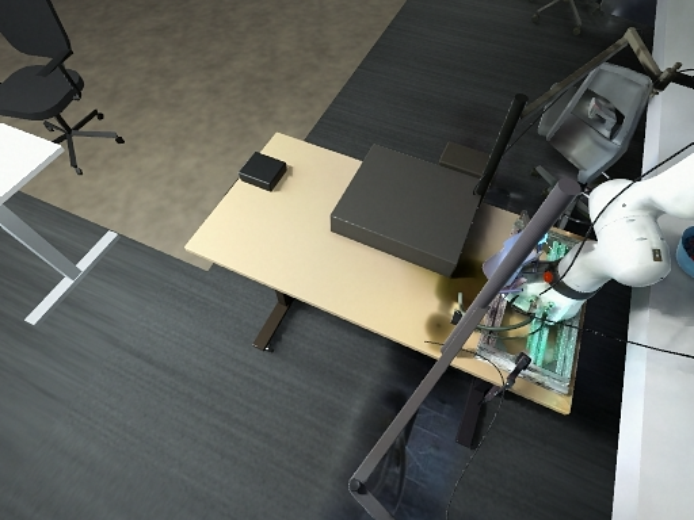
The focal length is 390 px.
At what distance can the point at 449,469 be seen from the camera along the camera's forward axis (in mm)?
1771

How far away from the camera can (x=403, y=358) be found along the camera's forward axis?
2.04 metres

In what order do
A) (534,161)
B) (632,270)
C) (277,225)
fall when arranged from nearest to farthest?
(632,270)
(277,225)
(534,161)

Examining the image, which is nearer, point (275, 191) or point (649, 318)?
point (649, 318)

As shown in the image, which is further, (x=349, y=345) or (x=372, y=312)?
(x=349, y=345)

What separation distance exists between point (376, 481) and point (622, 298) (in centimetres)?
169.6

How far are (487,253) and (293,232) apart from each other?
25.19 inches

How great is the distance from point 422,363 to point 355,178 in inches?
45.03

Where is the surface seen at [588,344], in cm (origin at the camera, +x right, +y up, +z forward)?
(128.7, -45.1, 207.2)

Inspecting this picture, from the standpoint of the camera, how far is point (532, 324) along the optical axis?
3.722 ft

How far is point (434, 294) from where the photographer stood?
118.9cm

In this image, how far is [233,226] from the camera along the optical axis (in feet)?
4.27

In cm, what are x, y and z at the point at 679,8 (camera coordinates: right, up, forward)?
(155.8, 117.8, 182.4)

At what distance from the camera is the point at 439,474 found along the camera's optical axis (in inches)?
69.27

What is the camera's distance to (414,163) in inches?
53.01

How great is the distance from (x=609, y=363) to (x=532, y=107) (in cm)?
158.9

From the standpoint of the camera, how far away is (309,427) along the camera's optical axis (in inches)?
73.47
